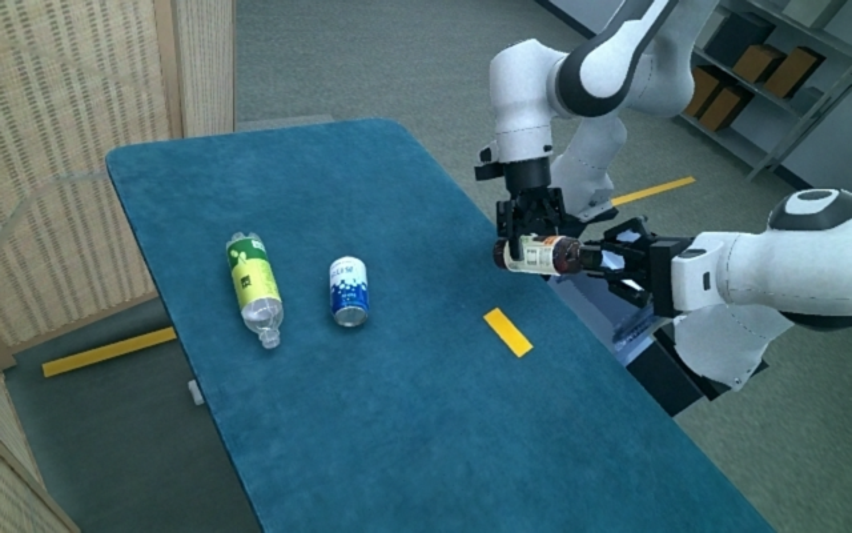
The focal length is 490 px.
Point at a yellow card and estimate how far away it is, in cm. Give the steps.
Location: (502, 321)
Edges: (490, 311), (525, 351)
Apparent span = √((525 − 490)² + (351 − 311)²) = 53 px
Actual span ≈ 10.3 cm
Distance = focal length × actual span / apparent span = 490 × 10.3 / 53 = 95.2 cm
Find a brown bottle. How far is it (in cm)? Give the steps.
Location: (551, 253)
Edges: (537, 272), (541, 236)
Apparent span = √((541 − 537)² + (272 − 236)²) = 36 px
Actual span ≈ 6.1 cm
Distance = focal length × actual span / apparent span = 490 × 6.1 / 36 = 83.0 cm
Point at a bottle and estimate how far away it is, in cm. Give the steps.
Location: (249, 257)
Edges: (237, 294), (275, 285)
Apparent span = √((275 − 237)² + (294 − 285)²) = 39 px
Actual span ≈ 6.0 cm
Distance = focal length × actual span / apparent span = 490 × 6.0 / 39 = 75.4 cm
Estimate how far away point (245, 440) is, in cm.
67.9
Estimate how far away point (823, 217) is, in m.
0.54
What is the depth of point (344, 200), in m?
1.07
